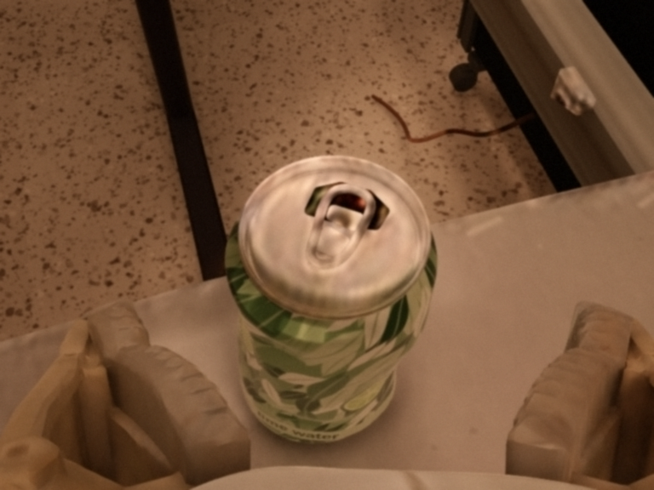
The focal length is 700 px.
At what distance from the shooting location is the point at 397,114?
1.496 m

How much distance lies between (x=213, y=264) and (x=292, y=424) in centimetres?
103.2

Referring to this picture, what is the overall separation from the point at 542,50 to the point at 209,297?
78.9cm

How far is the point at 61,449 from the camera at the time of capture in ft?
0.375

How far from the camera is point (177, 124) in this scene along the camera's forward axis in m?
1.451

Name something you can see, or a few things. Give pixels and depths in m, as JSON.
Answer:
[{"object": "green drink can", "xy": [306, 333], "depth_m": 0.185}]

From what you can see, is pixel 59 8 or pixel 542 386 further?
pixel 59 8

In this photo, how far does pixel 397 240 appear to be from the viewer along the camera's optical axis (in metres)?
0.194

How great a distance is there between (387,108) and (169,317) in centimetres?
126.9

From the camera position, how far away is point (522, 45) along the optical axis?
3.328 ft

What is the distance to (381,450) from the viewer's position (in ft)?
0.924

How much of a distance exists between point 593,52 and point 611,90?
71mm

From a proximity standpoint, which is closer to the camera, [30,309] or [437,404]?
[437,404]

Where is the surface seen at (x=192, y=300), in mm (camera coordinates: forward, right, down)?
(317, -61, 25)

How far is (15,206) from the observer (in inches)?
55.00

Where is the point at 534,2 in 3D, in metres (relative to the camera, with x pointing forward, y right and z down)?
(0.986, 0.293, -0.343)

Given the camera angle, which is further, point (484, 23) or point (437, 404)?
point (484, 23)

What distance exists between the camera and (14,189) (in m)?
1.419
